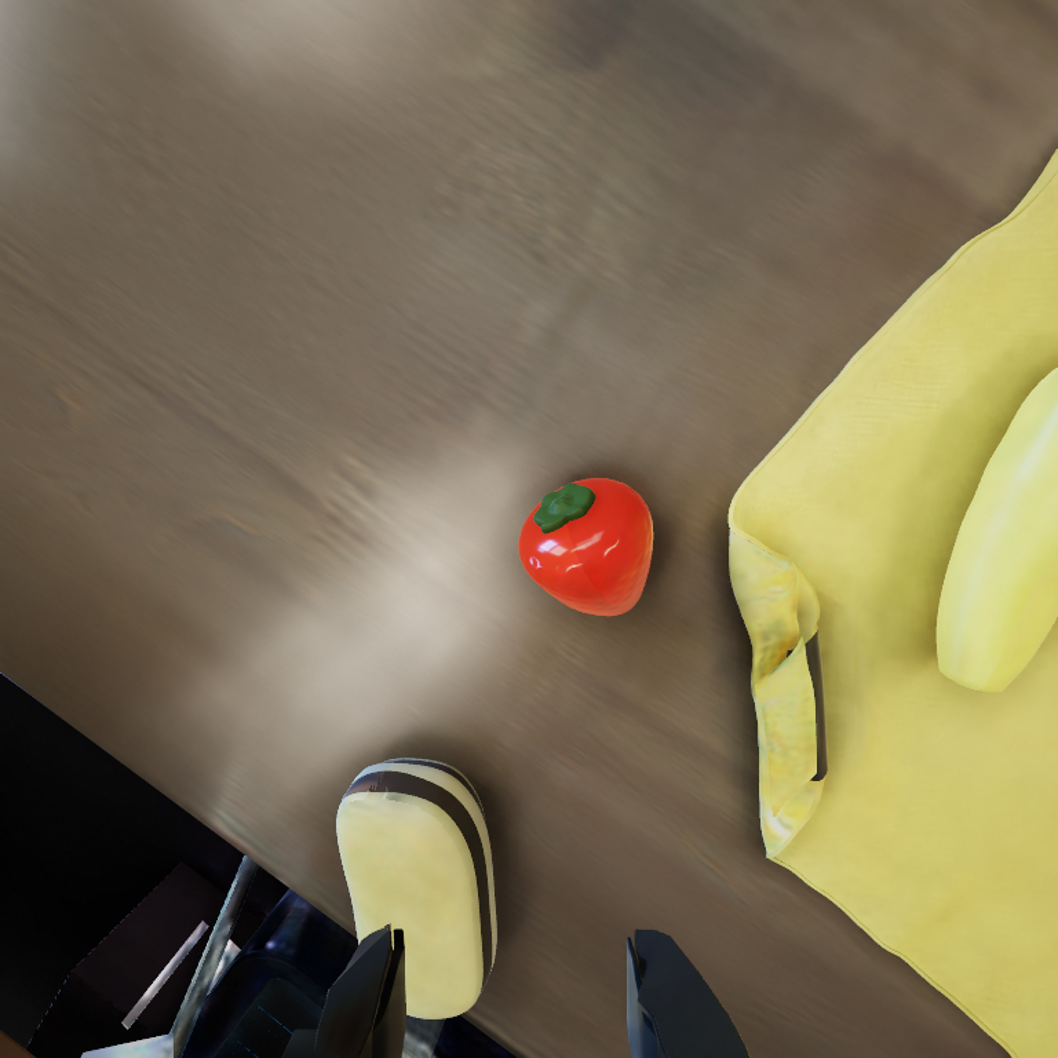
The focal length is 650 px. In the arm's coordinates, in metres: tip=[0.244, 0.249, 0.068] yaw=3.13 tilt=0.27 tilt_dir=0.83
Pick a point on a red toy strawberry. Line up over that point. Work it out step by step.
Red toy strawberry: pixel (576, 533)
Going straight down, the gripper lands at: (564, 776)
Gap right in the image ≈ 0.007 m
Gap up in the image ≈ 0.099 m
Image right, in the arm's axes = (cos(yaw), sin(yaw)) = (cos(3.13), sin(3.13)) = (-1.000, 0.012)
Image up, in the arm's axes = (-sin(yaw), cos(yaw)) = (-0.012, -1.000)
Move = gap right × image right + gap up × image up = 0.007 × (-1.000, 0.012) + 0.099 × (-0.012, -1.000) = (-0.008, -0.099) m
Goal = tip + move = (0.244, 0.249) + (-0.008, -0.099) = (0.236, 0.150) m
Length of the move = √((-0.008)² + (-0.099)²) = 0.099 m
Lined up before the move (within 0.02 m)? 0.099 ≥ 0.02, so no
